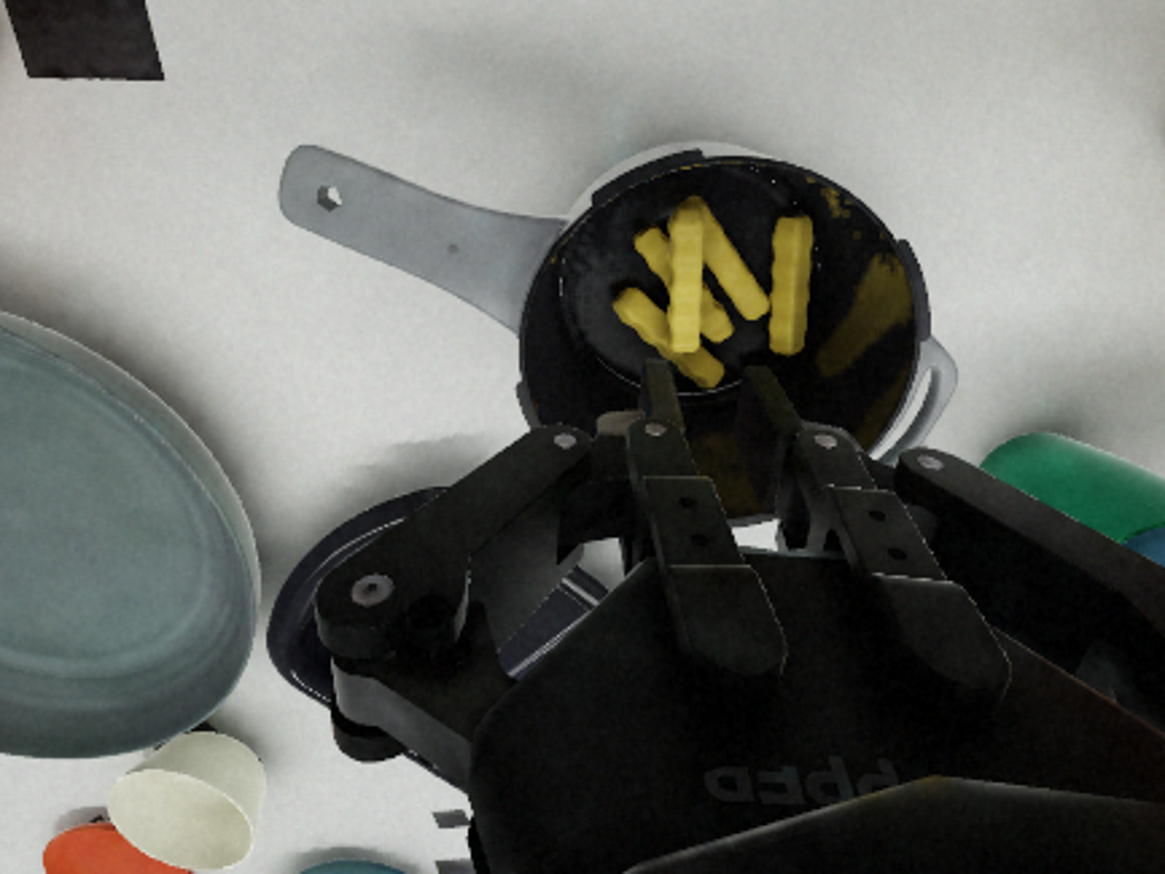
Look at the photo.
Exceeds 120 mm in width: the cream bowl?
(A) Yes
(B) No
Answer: B
